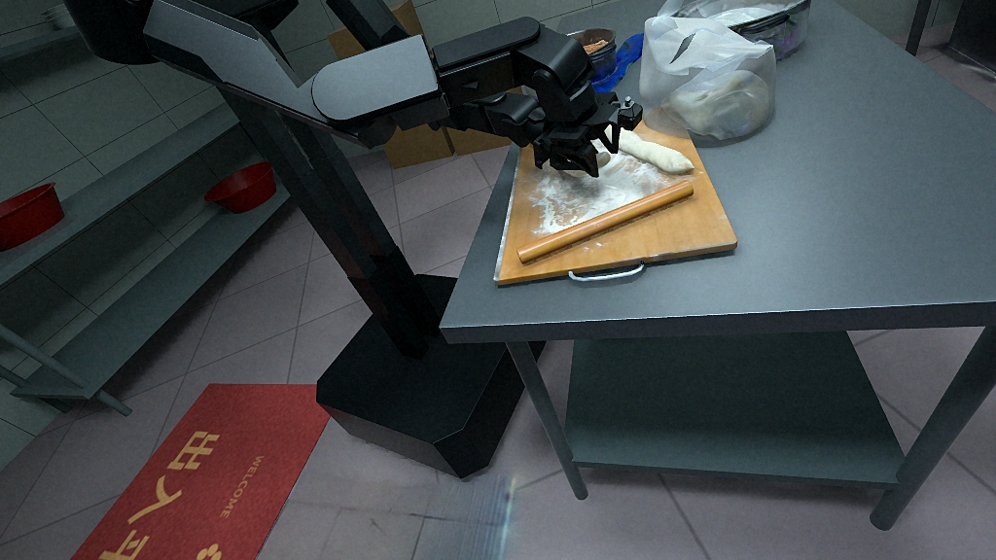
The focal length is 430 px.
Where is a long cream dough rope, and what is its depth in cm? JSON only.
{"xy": [636, 146], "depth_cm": 78.8}
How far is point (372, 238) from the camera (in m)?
1.180
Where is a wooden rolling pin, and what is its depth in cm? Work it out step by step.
Pixel: (532, 251)
Endpoints: (518, 257), (692, 186)
Span in pixels = sqrt((692 - 518)^2 + (257 - 186)^2) = 188 px
Physical span: about 28.4 cm
Distance from the camera = focal length * physical span / span in pixels = 430 * 28.4 / 188 = 65.0 cm
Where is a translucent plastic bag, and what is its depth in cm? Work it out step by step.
Pixel: (695, 85)
Endpoints: (640, 73), (775, 73)
Span in pixels = 775 - 640 = 135 px
Physical span: about 23.9 cm
Distance from the camera = focal length * physical span / span in pixels = 430 * 23.9 / 135 = 76.1 cm
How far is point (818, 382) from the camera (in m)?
0.984
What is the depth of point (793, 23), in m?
0.916
